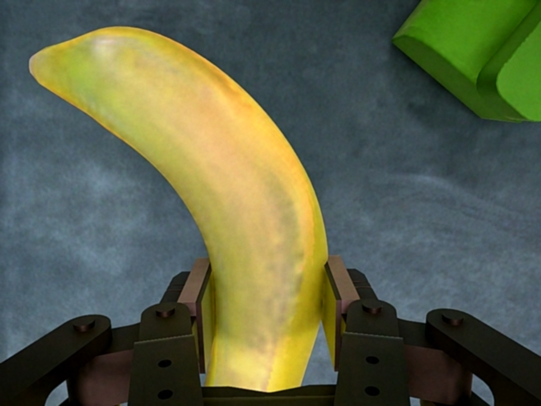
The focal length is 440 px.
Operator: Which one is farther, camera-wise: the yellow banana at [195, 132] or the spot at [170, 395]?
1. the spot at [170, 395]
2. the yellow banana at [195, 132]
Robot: 2.
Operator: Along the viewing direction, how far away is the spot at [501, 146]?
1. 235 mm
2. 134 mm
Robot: 1.
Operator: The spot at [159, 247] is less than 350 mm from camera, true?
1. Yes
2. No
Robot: 1.
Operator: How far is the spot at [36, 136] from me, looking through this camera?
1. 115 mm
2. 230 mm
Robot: 2.
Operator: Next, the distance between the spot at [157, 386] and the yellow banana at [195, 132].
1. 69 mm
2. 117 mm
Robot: 1.
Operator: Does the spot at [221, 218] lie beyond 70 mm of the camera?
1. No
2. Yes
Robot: 2.
